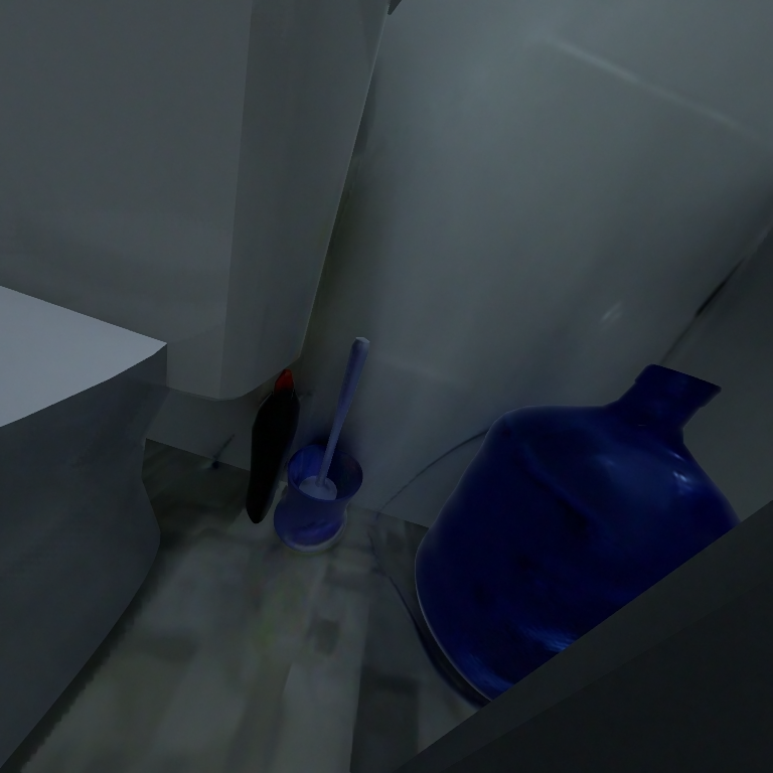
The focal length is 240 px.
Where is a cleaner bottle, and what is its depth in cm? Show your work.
Position in the image: (282, 417)
Edge pixels: (250, 448), (286, 460)
Apparent size = sqrt((286 - 250)^2 + (460 - 448)^2) = 38 px
Actual size ≈ 6.2 cm
Distance from the camera = focal length * actual size / apparent size = 240 * 6.2 / 38 = 39.2 cm
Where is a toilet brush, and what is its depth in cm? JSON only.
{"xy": [352, 372], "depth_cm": 34.5}
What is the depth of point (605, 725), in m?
0.089
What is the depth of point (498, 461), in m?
0.304
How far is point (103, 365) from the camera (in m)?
0.144
